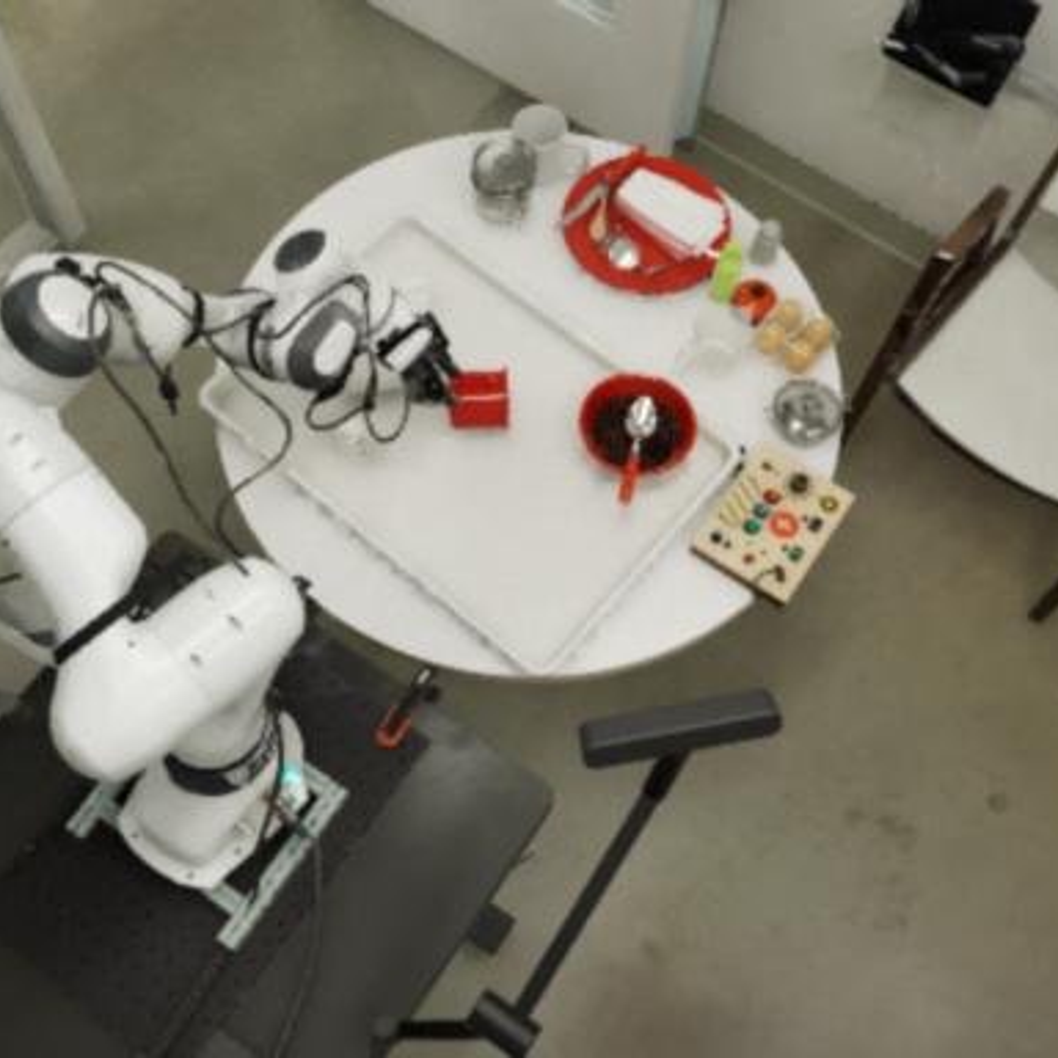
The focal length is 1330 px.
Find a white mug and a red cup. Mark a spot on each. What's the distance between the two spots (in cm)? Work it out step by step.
White mug: at (546, 125), depth ~ 205.6 cm
Red cup: at (486, 414), depth ~ 183.0 cm
Offset in the image plane ~ 47.3 cm
Depth offset = 205.6 - 183.0 = 22.6 cm
Distance = sqrt(offset in the image plane**2 + depth offset**2) = sqrt(47.3**2 + 22.6**2) = 52.4 cm
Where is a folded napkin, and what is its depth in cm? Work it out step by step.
Position in the image: (673, 216)
Edges: (628, 176), (712, 242)
Size in the image = sqrt((712 - 628)**2 + (242 - 176)**2) = 107 px
Actual size ~ 16.5 cm
Depth = focal length * actual size / size in the image = 1330 * 16.5 / 107 = 205.1 cm
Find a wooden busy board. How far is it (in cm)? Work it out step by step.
Position in the image: (789, 513)
Edges: (724, 495), (817, 556)
Size in the image = sqrt((817 - 724)**2 + (556 - 495)**2) = 111 px
Actual size ~ 15.0 cm
Depth = focal length * actual size / size in the image = 1330 * 15.0 / 111 = 179.7 cm
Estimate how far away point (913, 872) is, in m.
2.390
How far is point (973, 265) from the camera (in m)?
2.523
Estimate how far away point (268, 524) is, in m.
1.830
